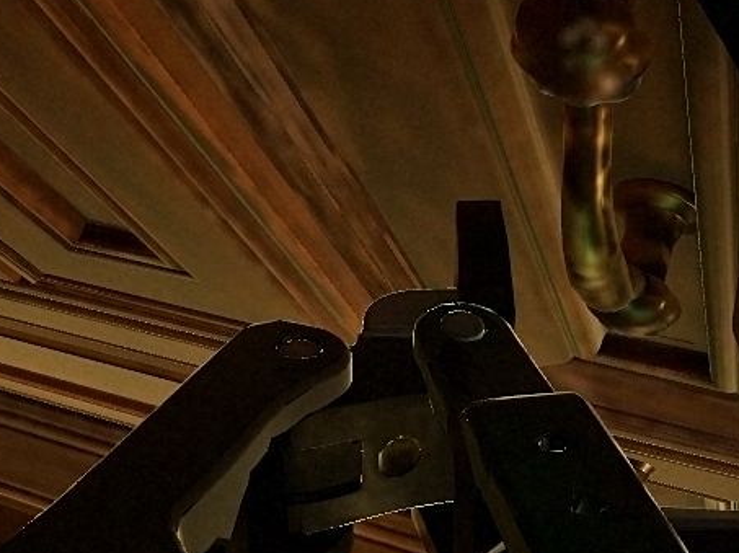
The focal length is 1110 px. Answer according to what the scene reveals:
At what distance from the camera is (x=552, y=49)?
0.430 ft

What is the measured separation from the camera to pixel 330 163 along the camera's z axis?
23.0 cm

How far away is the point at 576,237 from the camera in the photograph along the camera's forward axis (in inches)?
6.08

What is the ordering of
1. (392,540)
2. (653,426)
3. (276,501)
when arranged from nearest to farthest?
(276,501)
(653,426)
(392,540)

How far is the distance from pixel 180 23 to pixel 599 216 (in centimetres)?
8.8

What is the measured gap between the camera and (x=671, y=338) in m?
0.275

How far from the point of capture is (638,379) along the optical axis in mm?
287

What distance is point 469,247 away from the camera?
0.147 meters

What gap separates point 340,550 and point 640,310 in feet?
0.289

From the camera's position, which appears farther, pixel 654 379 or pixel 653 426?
pixel 653 426

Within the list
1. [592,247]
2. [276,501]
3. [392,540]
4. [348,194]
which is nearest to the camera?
[276,501]

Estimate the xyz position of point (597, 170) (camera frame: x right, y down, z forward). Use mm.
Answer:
(30, -14, 148)

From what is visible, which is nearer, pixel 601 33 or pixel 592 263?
pixel 601 33

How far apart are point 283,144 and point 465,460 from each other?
13.8cm

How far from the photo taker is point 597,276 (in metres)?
0.159

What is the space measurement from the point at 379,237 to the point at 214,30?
0.076 metres

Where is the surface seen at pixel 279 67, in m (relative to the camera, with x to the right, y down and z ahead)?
(-0.016, -0.038, 0.202)

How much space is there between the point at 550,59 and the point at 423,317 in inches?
1.35

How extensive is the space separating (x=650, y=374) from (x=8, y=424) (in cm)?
57.5

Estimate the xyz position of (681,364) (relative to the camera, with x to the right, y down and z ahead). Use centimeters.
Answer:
(7.8, 2.2, 27.6)

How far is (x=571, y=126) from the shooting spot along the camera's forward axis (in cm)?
14.5

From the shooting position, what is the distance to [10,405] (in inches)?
29.91

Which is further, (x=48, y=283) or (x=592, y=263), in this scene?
(x=48, y=283)
